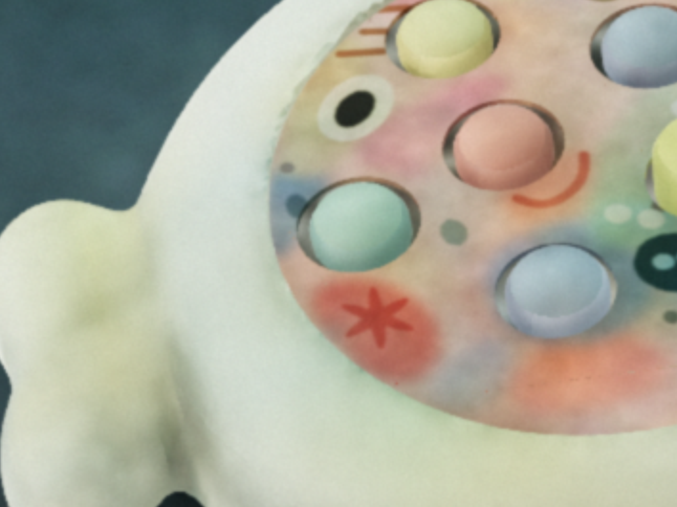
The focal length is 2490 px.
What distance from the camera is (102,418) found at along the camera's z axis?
0.50m

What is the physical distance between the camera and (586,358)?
1.583ft

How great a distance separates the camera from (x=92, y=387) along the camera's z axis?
1.663 feet

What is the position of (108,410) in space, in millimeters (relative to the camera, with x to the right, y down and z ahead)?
(-46, 32, 503)

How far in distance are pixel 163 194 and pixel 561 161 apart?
0.09m

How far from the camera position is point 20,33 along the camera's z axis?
640 mm

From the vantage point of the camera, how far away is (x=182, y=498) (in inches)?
21.16

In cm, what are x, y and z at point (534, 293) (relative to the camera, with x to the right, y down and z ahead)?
(3.9, 0.8, 48.9)

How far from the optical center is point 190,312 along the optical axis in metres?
0.51

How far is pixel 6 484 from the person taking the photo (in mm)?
506

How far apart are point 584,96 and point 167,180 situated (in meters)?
0.09

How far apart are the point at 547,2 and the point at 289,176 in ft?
0.24

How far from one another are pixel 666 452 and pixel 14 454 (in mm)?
133

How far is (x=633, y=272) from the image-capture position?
1.622 ft

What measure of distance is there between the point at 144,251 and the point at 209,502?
0.189 ft

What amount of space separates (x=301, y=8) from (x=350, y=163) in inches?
2.04

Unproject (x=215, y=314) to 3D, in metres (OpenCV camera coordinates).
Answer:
(-0.025, 0.012, 0.508)

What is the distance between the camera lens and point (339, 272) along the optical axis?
0.51 metres
